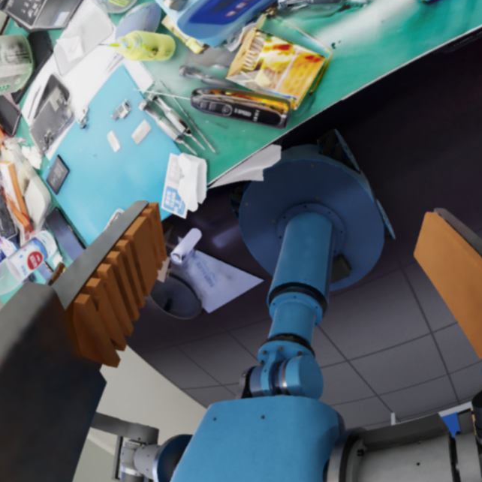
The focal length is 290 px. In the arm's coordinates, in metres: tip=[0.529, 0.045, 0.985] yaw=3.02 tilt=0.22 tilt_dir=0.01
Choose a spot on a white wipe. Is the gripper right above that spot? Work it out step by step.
White wipe: pixel (194, 188)
Where the gripper would land: (331, 89)
Offset right in the picture ≈ -0.167 m
Offset up in the picture ≈ -0.114 m
Picture right, in the arm's axes = (cos(yaw), sin(yaw)) = (cos(3.02), sin(3.02)) = (-0.993, 0.121)
Picture up, in the arm's axes = (-sin(yaw), cos(yaw)) = (-0.121, -0.993)
Move = offset right × picture right + offset up × picture up = -0.167 × (-0.993, 0.121) + (-0.114) × (-0.121, -0.993) = (0.180, 0.093) m
Target = tip + move = (0.529, 0.045) + (0.180, 0.093) = (0.709, 0.138) m
Length of the move = √(0.180² + 0.093²) = 0.203 m
Lined up (within 0.02 m)? 0.203 ≥ 0.02, so no
